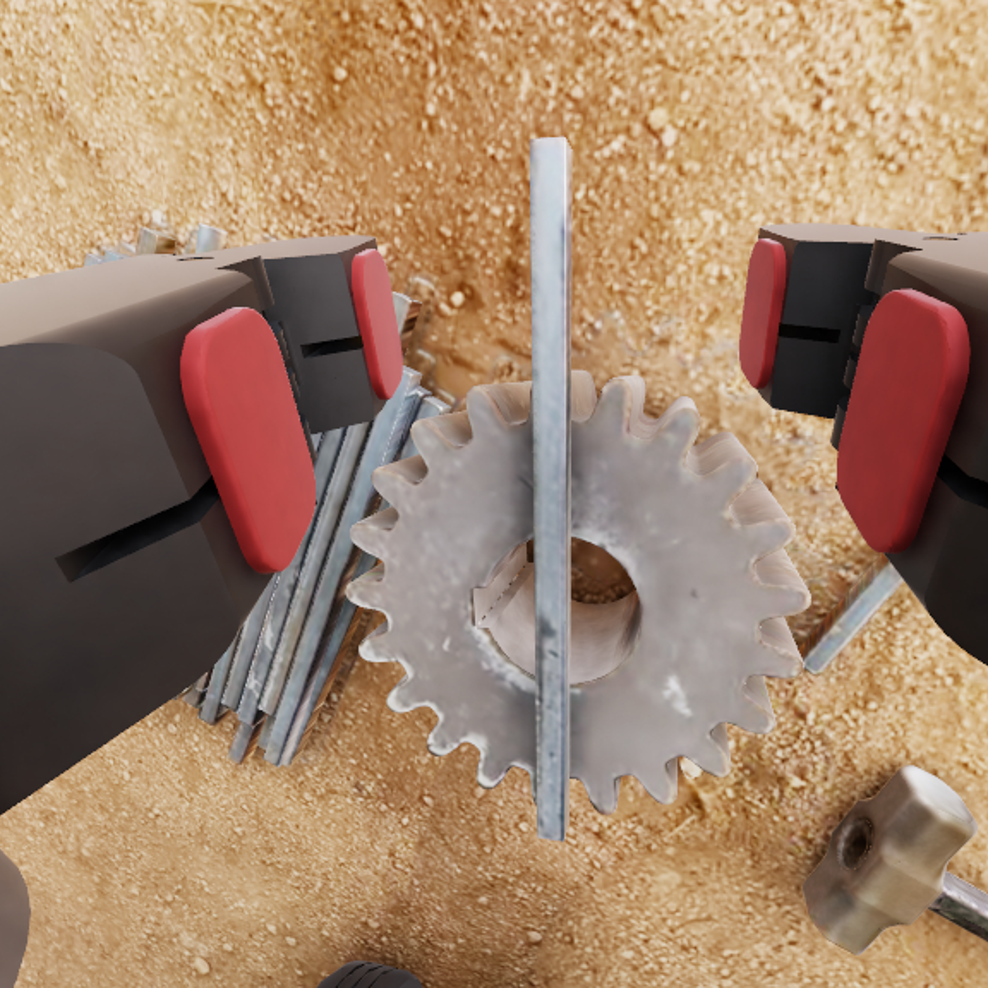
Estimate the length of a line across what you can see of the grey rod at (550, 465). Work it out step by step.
Actual size ~ 25.1 cm
Endpoints: (550, 137), (550, 840)
Size in the image = 840 - 137 = 703 px
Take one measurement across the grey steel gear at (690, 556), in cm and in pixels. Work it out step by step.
Actual size ~ 13.7 cm
Endpoints: (689, 759), (691, 399)
Size in the image = sqrt((691 - 689)**2 + (759 - 399)**2) = 360 px
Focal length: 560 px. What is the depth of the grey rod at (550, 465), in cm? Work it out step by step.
Distance = focal length * actual size / size in the image = 560 * 25.1 / 703 = 20.0 cm
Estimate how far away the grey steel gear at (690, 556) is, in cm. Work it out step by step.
Distance = focal length * actual size / size in the image = 560 * 13.7 / 360 = 21.3 cm
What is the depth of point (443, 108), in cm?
25.7
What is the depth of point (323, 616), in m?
0.30
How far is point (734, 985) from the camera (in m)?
0.33
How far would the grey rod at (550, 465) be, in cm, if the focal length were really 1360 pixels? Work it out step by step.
Distance = focal length * actual size / size in the image = 1360 * 25.1 / 703 = 48.6 cm
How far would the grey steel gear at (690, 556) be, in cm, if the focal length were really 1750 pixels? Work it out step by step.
Distance = focal length * actual size / size in the image = 1750 * 13.7 / 360 = 66.6 cm
